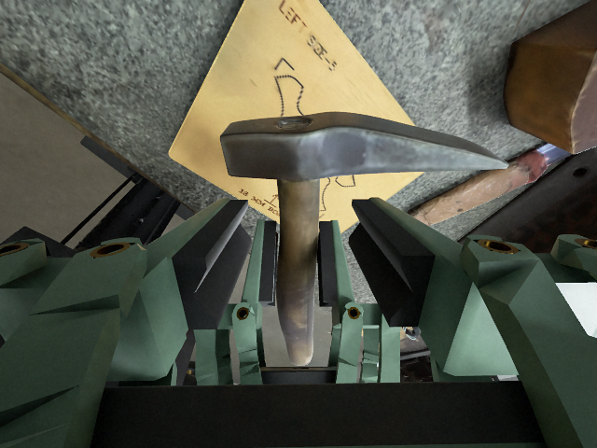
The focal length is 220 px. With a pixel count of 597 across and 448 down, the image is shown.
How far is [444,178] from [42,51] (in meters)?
0.38

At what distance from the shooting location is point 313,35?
0.504 ft

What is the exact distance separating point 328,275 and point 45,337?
4.49 inches

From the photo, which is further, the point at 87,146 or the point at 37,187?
the point at 37,187

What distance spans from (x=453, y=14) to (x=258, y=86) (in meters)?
0.15

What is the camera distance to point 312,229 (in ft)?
0.44

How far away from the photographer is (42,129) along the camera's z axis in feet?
3.61

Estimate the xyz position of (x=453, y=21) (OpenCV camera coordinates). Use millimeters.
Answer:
(114, -148, 164)

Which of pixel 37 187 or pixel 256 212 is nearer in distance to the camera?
pixel 256 212

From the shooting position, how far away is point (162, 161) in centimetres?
23.2

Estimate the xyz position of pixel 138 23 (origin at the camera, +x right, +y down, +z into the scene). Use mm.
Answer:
(-115, -144, 162)

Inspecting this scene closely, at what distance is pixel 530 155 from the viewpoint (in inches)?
8.82

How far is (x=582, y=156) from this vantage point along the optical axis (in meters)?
0.23

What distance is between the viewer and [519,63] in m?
0.17

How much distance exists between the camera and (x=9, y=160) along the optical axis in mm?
1202

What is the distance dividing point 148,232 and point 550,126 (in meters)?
0.85

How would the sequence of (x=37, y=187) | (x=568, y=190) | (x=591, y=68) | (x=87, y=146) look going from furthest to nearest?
(x=37, y=187)
(x=87, y=146)
(x=568, y=190)
(x=591, y=68)
